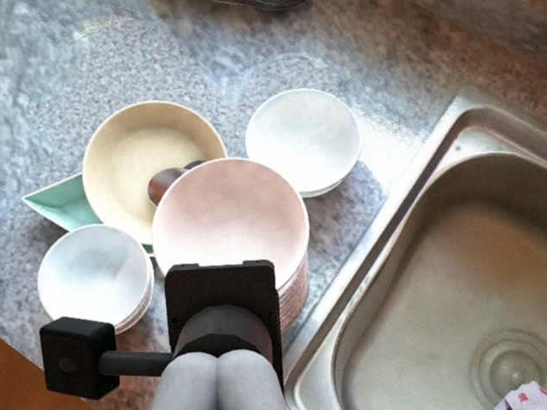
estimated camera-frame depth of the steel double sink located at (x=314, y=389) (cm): 71
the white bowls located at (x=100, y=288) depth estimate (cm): 71
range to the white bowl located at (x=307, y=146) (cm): 78
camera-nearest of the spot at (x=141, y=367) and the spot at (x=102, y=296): spot at (x=141, y=367)
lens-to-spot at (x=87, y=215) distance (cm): 76
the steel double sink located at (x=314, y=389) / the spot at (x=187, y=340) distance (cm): 36
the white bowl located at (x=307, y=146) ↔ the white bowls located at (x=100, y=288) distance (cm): 27
